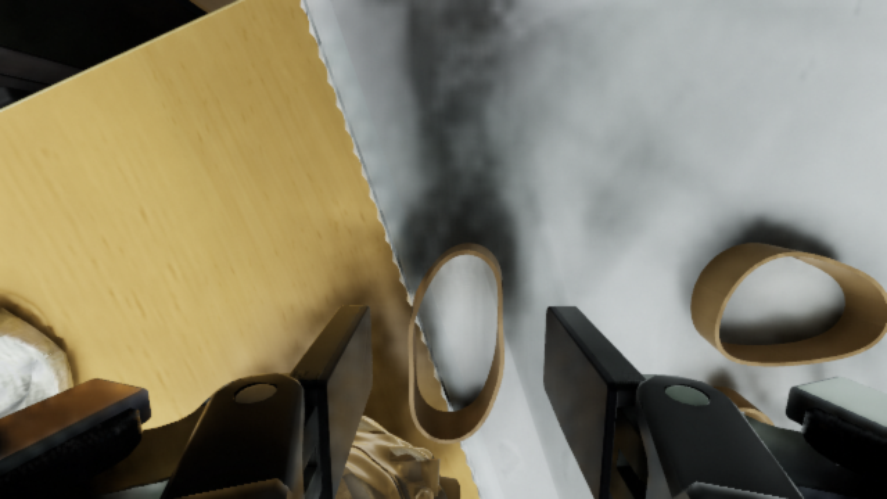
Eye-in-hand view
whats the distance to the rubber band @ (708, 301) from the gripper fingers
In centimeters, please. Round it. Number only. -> 7
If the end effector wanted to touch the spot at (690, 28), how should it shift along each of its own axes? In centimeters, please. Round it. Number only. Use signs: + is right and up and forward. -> 6, 8, 2
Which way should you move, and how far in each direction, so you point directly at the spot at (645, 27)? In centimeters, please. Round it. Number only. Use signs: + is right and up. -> 5, 8
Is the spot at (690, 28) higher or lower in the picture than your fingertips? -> higher
